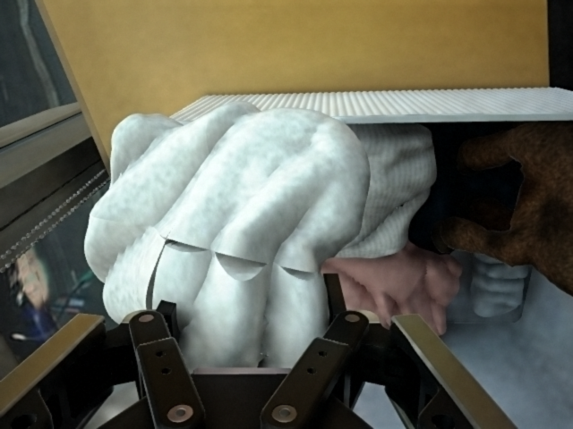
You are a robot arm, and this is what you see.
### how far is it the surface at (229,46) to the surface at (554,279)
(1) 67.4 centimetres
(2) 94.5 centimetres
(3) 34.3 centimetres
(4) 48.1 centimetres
(3) 34.3 centimetres

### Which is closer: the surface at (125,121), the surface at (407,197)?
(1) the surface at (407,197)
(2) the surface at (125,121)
(2) the surface at (125,121)

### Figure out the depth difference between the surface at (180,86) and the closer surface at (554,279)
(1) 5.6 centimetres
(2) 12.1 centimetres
(2) 12.1 centimetres

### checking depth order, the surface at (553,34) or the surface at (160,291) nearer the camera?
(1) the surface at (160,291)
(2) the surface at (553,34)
(1) the surface at (160,291)

